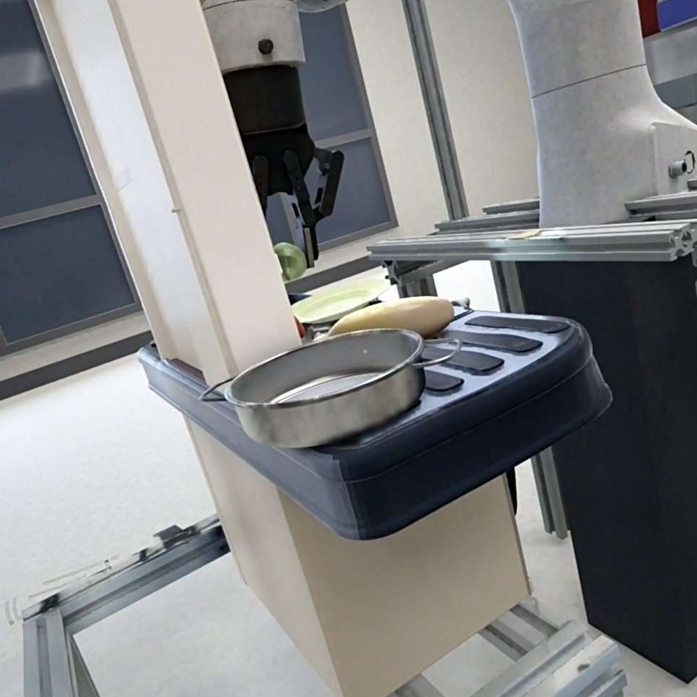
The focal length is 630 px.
What's the distance to the silver metal pot at (390,363) from the camera position? [cm] Answer in a sentence. Answer: From the lens, the silver metal pot at (390,363) is about 35.2 cm away.
What's the camera's distance to the light green plate at (316,307)? [cm] Answer in a sentence. Answer: The camera sees the light green plate at (316,307) at a depth of 54.4 cm.
Of the surface at (571,327) and the surface at (543,474), which lies nearer to the camera? Answer in a sentence. Answer: Between the surface at (571,327) and the surface at (543,474), the one more in the foreground is the surface at (571,327).
